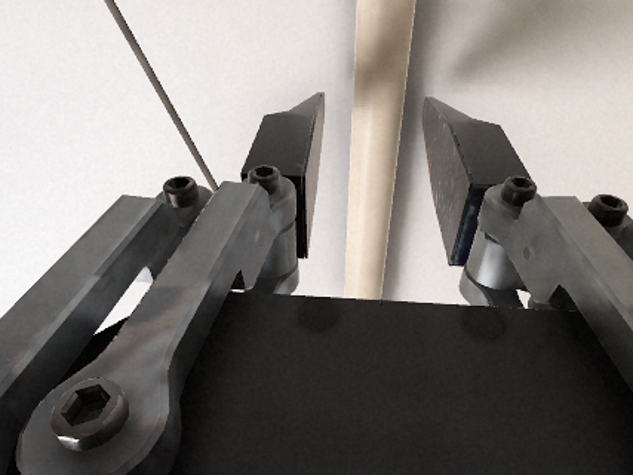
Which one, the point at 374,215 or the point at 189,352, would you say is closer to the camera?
the point at 189,352

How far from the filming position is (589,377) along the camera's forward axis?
4.4cm

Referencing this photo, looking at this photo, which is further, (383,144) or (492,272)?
(383,144)

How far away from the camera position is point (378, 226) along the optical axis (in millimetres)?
152

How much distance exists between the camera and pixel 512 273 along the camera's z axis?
7.4 centimetres

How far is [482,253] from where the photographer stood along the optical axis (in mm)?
74

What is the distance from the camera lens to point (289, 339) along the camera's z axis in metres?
0.048

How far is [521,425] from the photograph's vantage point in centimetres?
4.0

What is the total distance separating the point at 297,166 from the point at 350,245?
0.275ft

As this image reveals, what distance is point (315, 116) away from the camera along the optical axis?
0.099 meters

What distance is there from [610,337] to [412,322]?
0.81 inches

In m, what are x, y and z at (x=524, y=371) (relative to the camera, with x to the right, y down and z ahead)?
(0.022, 0.014, 0.045)

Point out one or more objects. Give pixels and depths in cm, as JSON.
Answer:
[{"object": "beige pole", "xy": [377, 88], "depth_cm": 12.2}]

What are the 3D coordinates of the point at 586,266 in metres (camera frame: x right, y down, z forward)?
(0.031, 0.003, 0.048)

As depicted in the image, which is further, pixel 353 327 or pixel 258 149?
pixel 258 149

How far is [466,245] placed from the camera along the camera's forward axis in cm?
8.6
